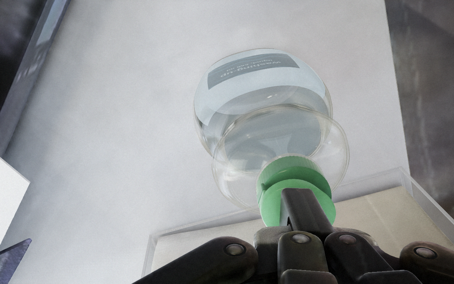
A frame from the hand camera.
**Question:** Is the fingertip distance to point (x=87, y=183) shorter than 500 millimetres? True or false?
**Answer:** true

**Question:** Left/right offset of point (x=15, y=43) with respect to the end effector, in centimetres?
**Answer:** 15.9 centimetres to the left

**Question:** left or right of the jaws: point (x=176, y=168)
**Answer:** left

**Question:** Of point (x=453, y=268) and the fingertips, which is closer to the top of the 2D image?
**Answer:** the fingertips

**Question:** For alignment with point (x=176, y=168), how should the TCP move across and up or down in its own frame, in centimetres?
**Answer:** 6.4 centimetres to the left, 7.1 centimetres down

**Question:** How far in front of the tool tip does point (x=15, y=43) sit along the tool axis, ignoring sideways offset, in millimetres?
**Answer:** 161 millimetres

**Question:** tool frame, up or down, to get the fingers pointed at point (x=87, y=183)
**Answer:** down

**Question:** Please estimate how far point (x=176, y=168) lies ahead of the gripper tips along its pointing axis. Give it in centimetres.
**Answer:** 23.7 centimetres

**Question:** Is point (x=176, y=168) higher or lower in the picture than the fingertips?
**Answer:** higher

